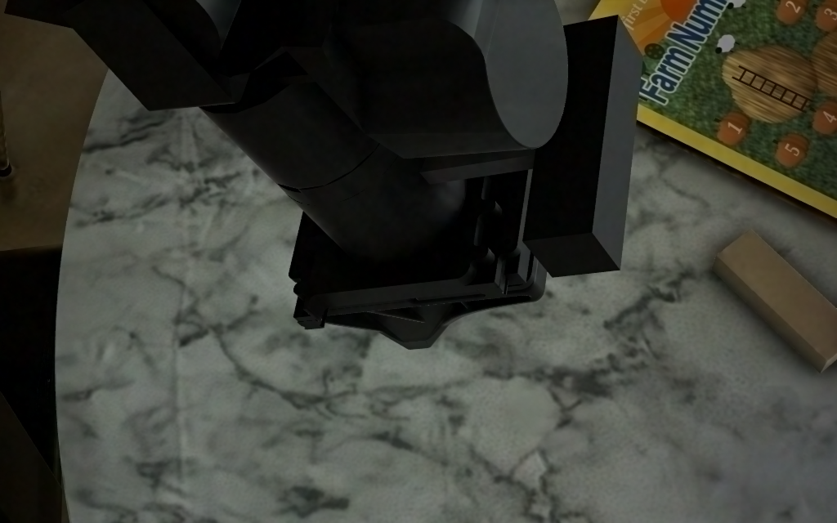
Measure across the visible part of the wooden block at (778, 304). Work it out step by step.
Actual span ≈ 2.8 cm
Endpoints: (764, 319), (804, 278)
Apparent span = √((804 - 764)² + (319 - 278)²) = 57 px
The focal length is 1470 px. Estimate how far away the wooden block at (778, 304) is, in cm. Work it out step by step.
Depth = focal length × actual span / apparent span = 1470 × 2.8 / 57 = 72.2 cm
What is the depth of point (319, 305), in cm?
57.0
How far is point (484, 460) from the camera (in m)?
0.698
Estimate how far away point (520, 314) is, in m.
0.735
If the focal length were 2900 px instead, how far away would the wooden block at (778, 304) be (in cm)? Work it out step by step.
Depth = focal length × actual span / apparent span = 2900 × 2.8 / 57 = 142.5 cm
